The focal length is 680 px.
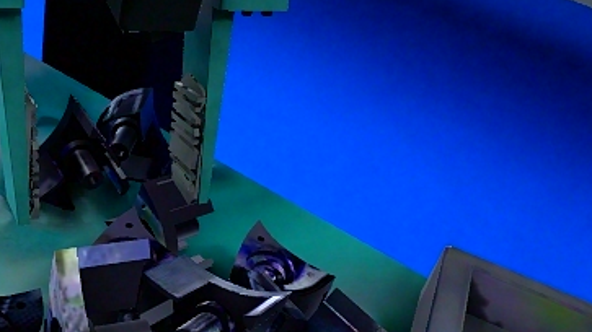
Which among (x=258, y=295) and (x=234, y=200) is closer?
(x=258, y=295)

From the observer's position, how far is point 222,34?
0.244m

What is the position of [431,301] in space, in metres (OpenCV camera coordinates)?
(0.081, 0.082, 0.414)

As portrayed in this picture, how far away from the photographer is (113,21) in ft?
2.209

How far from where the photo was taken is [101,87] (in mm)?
713

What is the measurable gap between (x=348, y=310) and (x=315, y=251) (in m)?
0.143

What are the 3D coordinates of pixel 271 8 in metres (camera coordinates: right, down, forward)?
(-0.009, -0.055, 0.243)

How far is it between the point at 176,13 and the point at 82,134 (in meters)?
0.289

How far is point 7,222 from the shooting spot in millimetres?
425

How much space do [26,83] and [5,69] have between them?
1.298ft

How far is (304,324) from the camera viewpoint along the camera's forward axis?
355mm

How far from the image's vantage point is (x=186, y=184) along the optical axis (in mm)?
264

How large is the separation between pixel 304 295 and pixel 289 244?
0.104 meters

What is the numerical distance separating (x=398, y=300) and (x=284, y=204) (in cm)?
11.7

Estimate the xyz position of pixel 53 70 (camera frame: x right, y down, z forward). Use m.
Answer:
(-0.221, -0.087, 0.607)

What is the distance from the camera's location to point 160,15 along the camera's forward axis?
191 millimetres

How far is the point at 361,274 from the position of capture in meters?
0.483

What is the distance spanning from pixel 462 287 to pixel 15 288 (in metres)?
0.269

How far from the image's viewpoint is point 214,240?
470 millimetres
